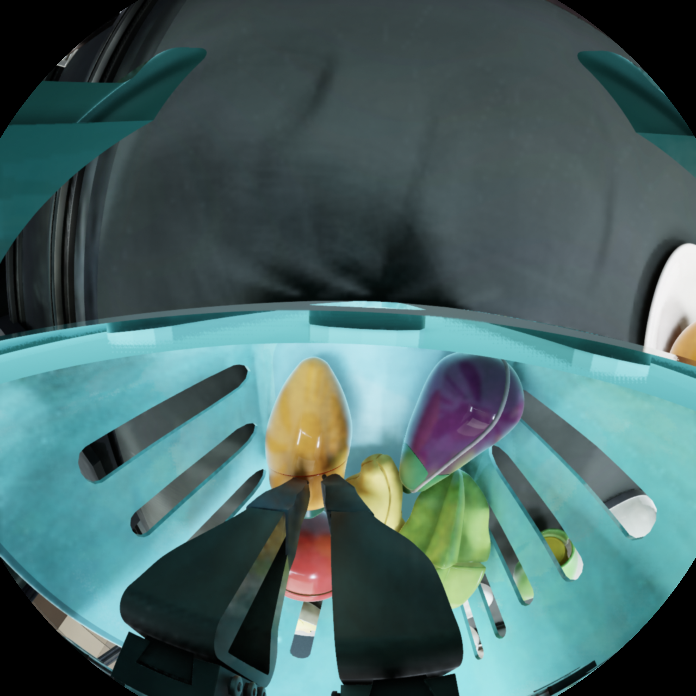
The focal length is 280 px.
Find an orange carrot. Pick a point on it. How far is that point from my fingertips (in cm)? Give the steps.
Where the fingertips would meet: pixel (316, 478), depth ≈ 10.2 cm
Orange carrot: pixel (326, 428), depth ≈ 9.8 cm
Forward = object depth - fingertip depth = 9.8 - 10.2 = -0.4 cm
Right of the fingertips ≈ 0.5 cm
Down from the fingertips ≈ -2.3 cm
Straight-line distance = √(forward² + right² + down²) = √((-0.4)² + 0.5² + (-2.3)²) = 2.4 cm
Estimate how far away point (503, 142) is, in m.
0.082
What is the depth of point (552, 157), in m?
0.079
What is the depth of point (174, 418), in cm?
15.6
